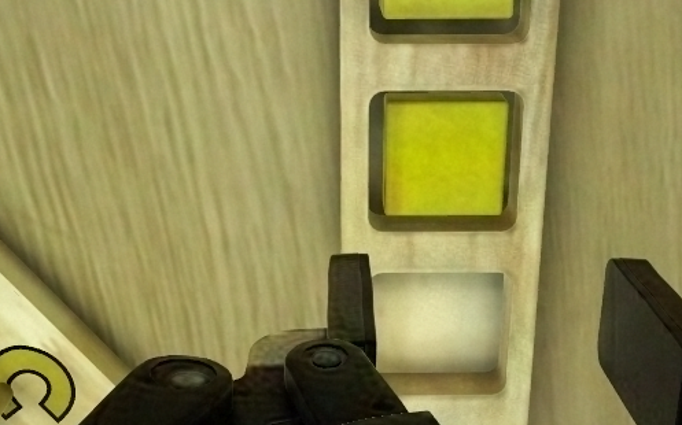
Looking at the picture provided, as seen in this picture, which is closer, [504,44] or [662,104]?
[504,44]

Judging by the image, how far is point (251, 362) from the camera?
131mm

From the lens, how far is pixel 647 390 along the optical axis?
0.146 meters

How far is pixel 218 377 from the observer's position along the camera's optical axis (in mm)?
115

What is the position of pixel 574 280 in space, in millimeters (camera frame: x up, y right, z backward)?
(-20, 67, -259)

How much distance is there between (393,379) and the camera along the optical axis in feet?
0.866

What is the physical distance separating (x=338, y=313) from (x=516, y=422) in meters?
0.137

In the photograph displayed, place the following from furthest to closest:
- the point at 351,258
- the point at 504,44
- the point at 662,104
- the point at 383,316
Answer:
the point at 383,316 → the point at 662,104 → the point at 504,44 → the point at 351,258

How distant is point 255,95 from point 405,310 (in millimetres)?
76

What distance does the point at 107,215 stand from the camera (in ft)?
0.819

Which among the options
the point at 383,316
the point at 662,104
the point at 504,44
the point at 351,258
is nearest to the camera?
the point at 351,258

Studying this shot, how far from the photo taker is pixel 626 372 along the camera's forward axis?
15.5 cm

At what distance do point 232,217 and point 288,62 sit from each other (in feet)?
0.155

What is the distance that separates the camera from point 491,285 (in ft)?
0.843

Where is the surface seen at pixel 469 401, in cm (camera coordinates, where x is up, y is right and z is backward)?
(-5.4, 3.7, -25.7)

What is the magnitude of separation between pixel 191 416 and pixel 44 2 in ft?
0.508

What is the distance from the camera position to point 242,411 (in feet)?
0.391

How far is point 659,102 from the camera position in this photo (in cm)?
23.9

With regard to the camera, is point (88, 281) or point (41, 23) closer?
point (41, 23)

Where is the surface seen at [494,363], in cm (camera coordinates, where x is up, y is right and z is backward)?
(-4.5, 4.5, -26.7)

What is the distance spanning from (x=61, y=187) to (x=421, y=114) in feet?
0.334

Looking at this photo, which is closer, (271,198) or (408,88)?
(408,88)

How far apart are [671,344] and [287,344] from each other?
58mm
